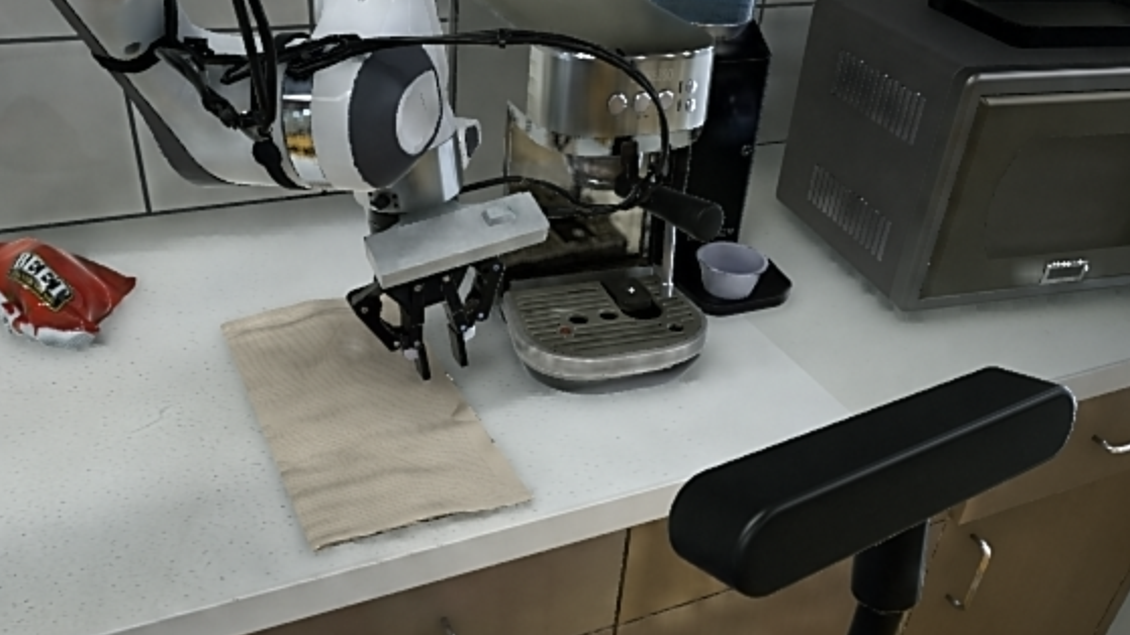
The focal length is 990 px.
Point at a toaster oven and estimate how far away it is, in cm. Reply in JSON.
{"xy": [1116, 183], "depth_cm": 103.9}
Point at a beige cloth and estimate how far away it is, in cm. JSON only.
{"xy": [387, 454], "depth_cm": 80.9}
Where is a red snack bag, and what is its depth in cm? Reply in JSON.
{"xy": [21, 294], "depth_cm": 88.8}
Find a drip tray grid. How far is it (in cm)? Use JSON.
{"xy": [567, 302], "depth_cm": 96.3}
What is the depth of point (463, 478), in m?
0.79
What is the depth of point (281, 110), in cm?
62.0
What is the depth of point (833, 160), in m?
1.14
